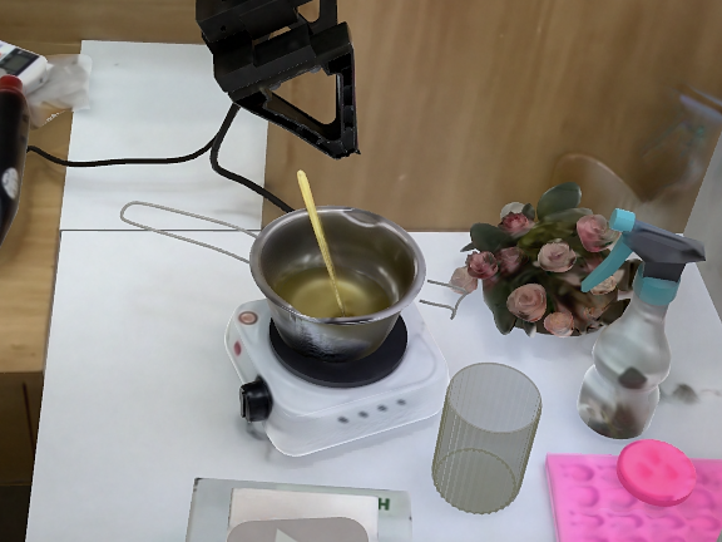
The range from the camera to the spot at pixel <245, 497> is 68.8 cm.
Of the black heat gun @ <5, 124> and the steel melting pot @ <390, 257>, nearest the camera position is the steel melting pot.
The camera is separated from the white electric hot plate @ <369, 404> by 86.4 cm.
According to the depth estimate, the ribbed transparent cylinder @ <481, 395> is 86.4 cm from the camera.
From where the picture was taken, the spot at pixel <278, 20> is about 57.8 cm away.
